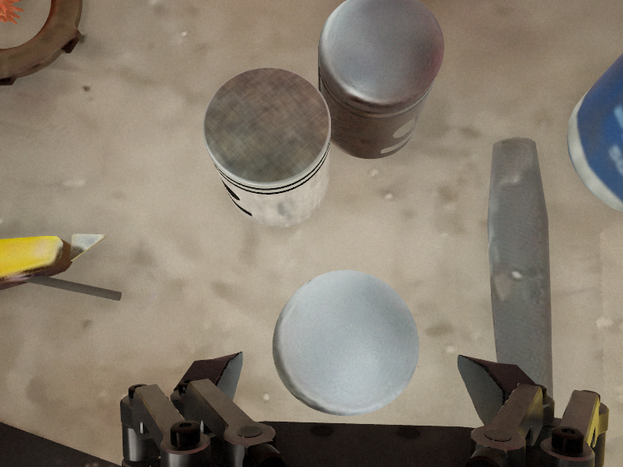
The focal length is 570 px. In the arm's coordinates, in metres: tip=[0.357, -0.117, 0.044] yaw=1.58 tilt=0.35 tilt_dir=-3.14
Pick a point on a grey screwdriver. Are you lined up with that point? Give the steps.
Grey screwdriver: at (64, 284)
Where the gripper would land: (343, 361)
Offset right in the image ~ -0.144 m
Offset up in the image ~ 0.036 m
Image right, in the arm's axes = (cos(yaw), sin(yaw)) = (cos(1.58), sin(1.58)) = (-0.009, 1.000)
Image up, in the arm's axes = (-sin(yaw), cos(yaw)) = (-1.000, -0.009)
Move = offset right * image right + offset up * image up = -0.144 * (-0.009, 1.000) + 0.036 * (-1.000, -0.009) = (-0.035, -0.144) m
Goal = tip + move = (0.357, -0.117) + (-0.035, -0.144) = (0.322, -0.261) m
Distance to move = sqrt((-0.035)**2 + (-0.144)**2) = 0.148 m
Lined up (within 0.02 m)? 0.148 >= 0.02, so no
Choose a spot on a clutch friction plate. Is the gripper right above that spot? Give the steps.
Clutch friction plate: at (34, 57)
Where the gripper would land: (343, 361)
Offset right in the image ~ -0.179 m
Offset up in the image ~ 0.169 m
Image right, in the arm's axes = (cos(yaw), sin(yaw)) = (cos(1.58), sin(1.58)) = (-0.009, 1.000)
Image up, in the arm's axes = (-sin(yaw), cos(yaw)) = (-1.000, -0.009)
Move = offset right * image right + offset up * image up = -0.179 * (-0.009, 1.000) + 0.169 * (-1.000, -0.009) = (-0.167, -0.181) m
Goal = tip + move = (0.357, -0.117) + (-0.167, -0.181) = (0.190, -0.298) m
Distance to move = sqrt((-0.167)**2 + (-0.181)**2) = 0.246 m
Lined up (within 0.02 m)? 0.246 >= 0.02, so no
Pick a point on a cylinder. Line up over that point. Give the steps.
Cylinder: at (260, 109)
Where the gripper would land: (343, 361)
Offset right in the image ~ -0.039 m
Offset up in the image ~ 0.102 m
Image right, in the arm's axes = (cos(yaw), sin(yaw)) = (cos(1.58), sin(1.58)) = (-0.009, 1.000)
Image up, in the arm's axes = (-sin(yaw), cos(yaw)) = (-1.000, -0.009)
Move = offset right * image right + offset up * image up = -0.039 * (-0.009, 1.000) + 0.102 * (-1.000, -0.009) = (-0.102, -0.040) m
Goal = tip + move = (0.357, -0.117) + (-0.102, -0.040) = (0.255, -0.157) m
Distance to move = sqrt((-0.102)**2 + (-0.040)**2) = 0.110 m
Lined up already (within 0.02 m)? 0.110 >= 0.02, so no
